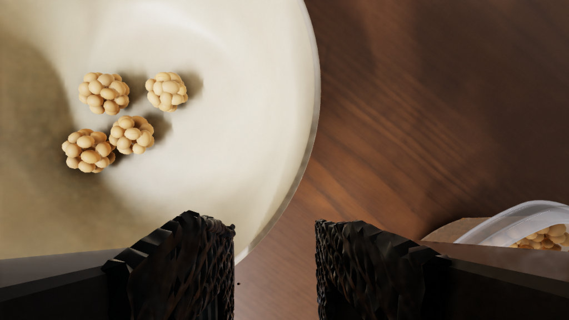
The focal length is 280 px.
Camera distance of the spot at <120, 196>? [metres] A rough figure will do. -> 0.16
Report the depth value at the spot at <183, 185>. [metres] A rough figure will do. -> 0.16
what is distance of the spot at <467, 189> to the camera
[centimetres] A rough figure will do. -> 21
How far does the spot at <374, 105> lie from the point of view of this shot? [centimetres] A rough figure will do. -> 21
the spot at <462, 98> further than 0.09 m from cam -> Yes.
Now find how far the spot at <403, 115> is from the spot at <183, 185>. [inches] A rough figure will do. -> 6
